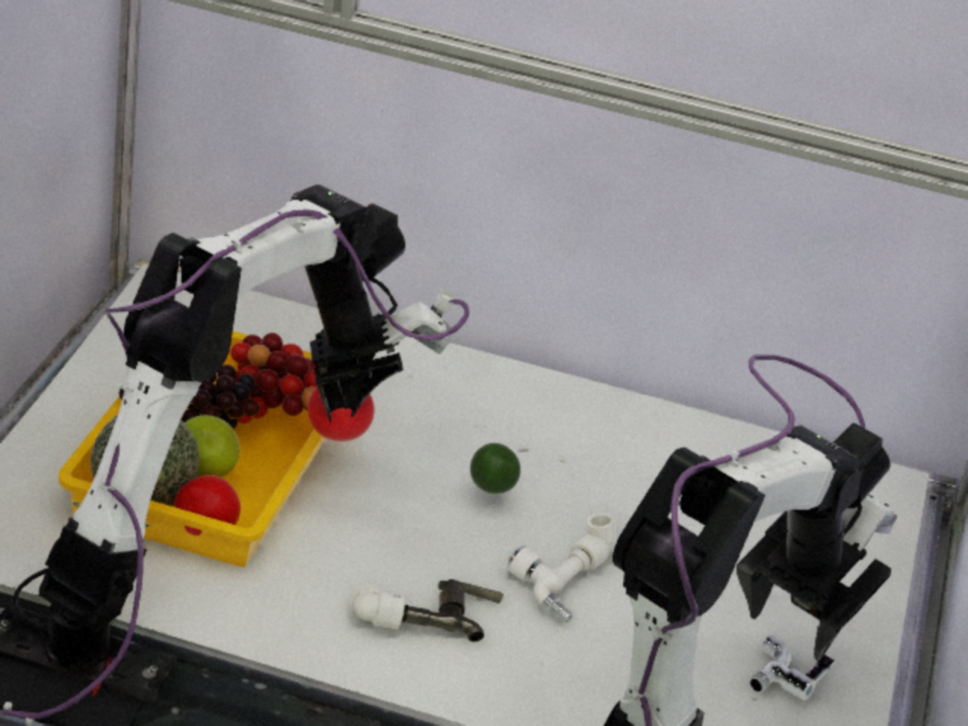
Prompt: I'd like the distance from the camera to the red apple at (189, 498). Report lengths in m. Roughly is fine.
Response: It's roughly 2.3 m from the lens.

